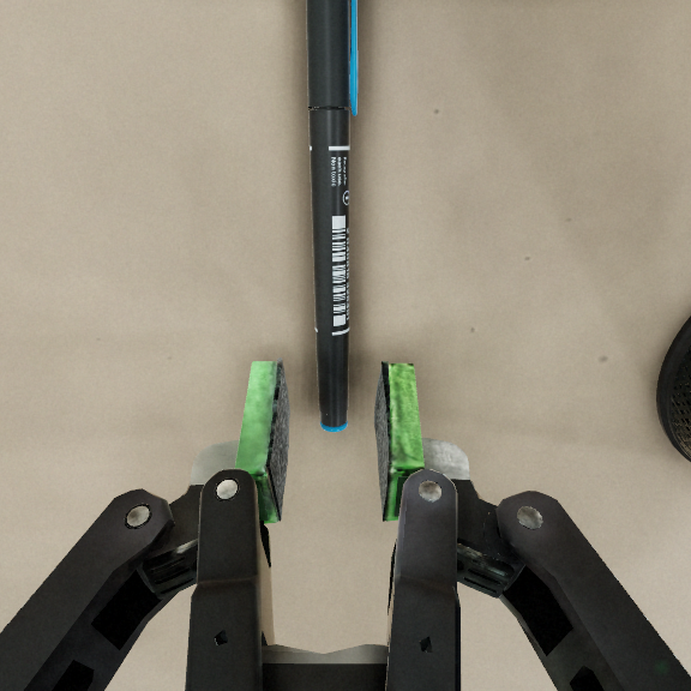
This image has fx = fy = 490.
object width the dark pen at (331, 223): 1 cm
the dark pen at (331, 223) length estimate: 9 cm
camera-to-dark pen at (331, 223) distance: 13 cm
